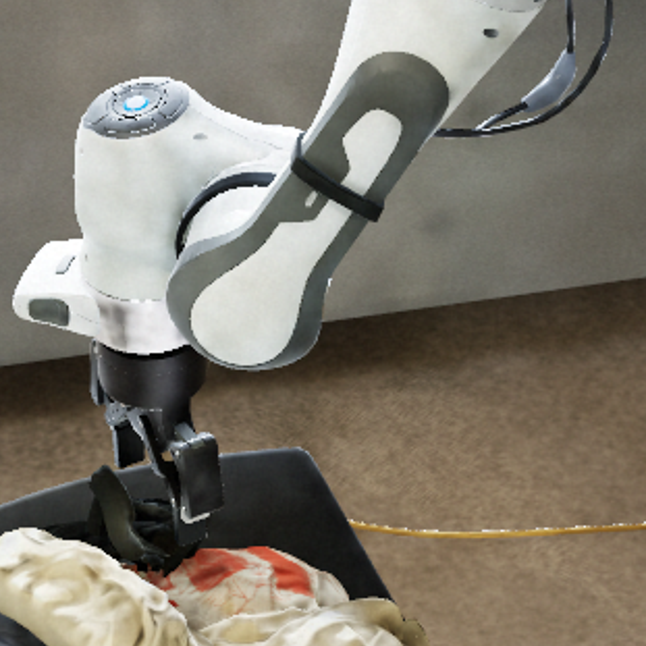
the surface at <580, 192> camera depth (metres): 3.59
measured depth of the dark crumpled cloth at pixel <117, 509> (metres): 2.69
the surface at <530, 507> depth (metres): 3.63
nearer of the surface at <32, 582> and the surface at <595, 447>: surface at <32, 582>
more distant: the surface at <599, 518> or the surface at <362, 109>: surface at <599, 518>
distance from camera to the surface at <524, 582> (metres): 3.55
